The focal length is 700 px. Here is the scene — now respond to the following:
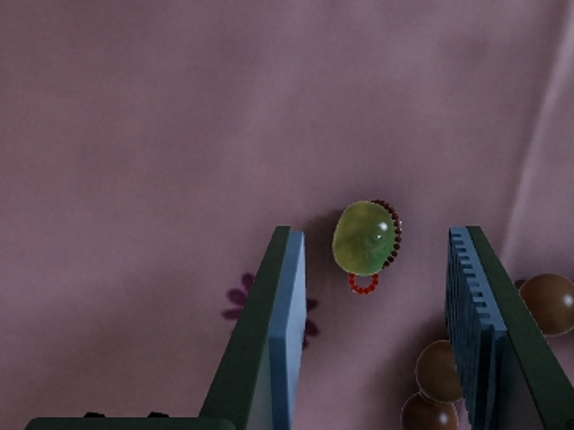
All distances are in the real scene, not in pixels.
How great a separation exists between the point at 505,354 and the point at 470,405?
18 millimetres

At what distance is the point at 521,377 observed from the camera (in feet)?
0.342

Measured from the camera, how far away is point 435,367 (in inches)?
7.05

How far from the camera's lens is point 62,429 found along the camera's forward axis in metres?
0.086

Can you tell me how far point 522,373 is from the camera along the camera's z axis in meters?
0.103

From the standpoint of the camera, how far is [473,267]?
0.137 metres

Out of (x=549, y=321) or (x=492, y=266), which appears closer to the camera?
(x=492, y=266)

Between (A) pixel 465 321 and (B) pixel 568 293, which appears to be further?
(B) pixel 568 293

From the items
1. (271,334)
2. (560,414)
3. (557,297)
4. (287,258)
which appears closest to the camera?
(560,414)

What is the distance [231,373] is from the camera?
107 mm

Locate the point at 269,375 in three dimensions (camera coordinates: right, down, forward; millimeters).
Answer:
(-3, 28, 121)

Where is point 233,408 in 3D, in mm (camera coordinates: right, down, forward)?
(-7, 27, 99)

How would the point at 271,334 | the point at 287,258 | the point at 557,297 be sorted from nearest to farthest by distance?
1. the point at 271,334
2. the point at 287,258
3. the point at 557,297

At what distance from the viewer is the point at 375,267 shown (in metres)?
0.169

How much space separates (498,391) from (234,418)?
0.161 ft

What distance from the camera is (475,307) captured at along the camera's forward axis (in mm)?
124

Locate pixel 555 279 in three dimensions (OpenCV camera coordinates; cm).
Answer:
(6.8, 1.6, 17.2)

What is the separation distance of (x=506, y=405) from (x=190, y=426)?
0.057 m

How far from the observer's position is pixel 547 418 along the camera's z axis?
0.093 meters

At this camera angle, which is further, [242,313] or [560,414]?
[242,313]

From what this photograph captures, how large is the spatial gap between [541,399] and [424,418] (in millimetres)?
93

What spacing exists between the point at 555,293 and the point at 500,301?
0.053 m
